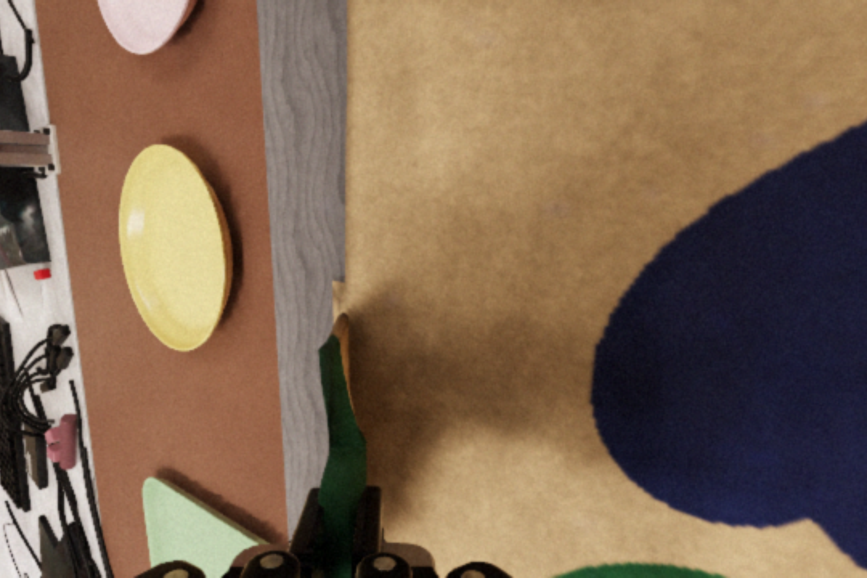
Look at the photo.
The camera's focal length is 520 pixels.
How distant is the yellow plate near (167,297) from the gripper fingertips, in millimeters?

426

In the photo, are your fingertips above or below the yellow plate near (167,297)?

below

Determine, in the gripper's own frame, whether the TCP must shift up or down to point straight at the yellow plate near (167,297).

up

